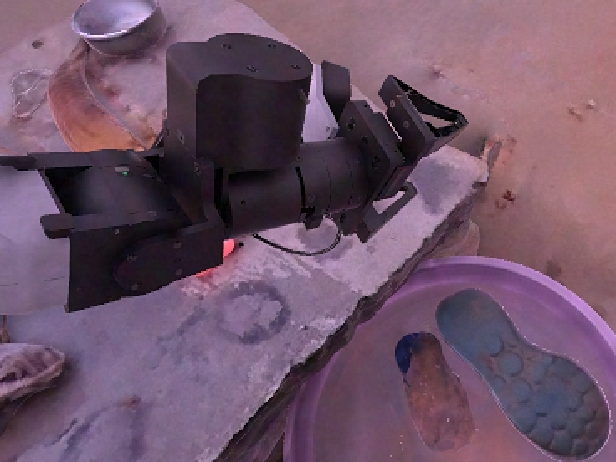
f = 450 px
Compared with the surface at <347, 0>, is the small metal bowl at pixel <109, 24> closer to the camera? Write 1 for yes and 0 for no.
1
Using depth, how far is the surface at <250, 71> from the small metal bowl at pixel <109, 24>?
The surface at <250, 71> and the small metal bowl at pixel <109, 24> sit about 80.9 cm from each other.
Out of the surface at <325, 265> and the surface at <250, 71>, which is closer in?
In the depth comparison of the surface at <325, 265> and the surface at <250, 71>, the closer one is the surface at <250, 71>.
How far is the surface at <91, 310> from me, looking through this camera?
The surface at <91, 310> lies at roughly 61.4 cm from the camera.
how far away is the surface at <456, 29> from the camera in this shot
Looking through the camera, the surface at <456, 29> is about 117.5 cm away.
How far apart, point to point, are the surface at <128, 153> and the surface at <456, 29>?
Measured in 3D, the distance from the surface at <128, 153> to the surface at <456, 29> is 114.6 cm.
